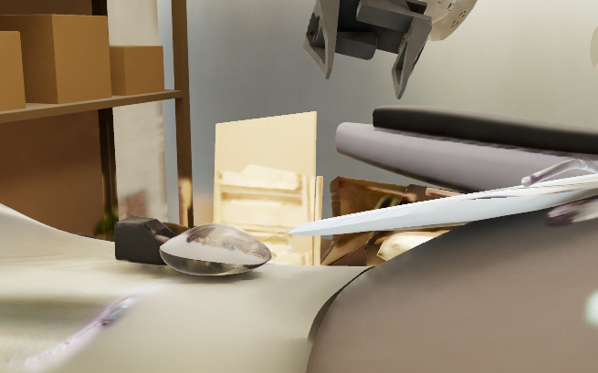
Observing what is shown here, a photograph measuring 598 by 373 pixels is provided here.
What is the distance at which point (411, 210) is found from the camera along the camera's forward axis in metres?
0.53

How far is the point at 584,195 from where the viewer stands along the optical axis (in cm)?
49.3

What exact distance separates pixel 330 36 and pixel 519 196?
0.30m

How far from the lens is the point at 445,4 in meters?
1.10

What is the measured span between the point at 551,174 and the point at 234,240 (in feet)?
0.91

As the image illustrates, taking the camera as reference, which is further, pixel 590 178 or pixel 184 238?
pixel 184 238

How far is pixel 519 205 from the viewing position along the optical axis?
49.8cm

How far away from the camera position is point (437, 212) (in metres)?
0.52

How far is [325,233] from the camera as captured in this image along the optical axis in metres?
0.59

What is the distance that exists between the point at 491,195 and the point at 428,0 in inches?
23.28

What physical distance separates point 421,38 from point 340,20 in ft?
0.30

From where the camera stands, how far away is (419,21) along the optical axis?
0.76m

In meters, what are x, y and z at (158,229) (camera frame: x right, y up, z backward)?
(-0.129, -0.039, -0.729)

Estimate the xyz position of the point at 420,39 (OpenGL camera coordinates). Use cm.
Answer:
(11.5, 13.9, -75.6)

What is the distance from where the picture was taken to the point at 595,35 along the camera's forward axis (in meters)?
0.42
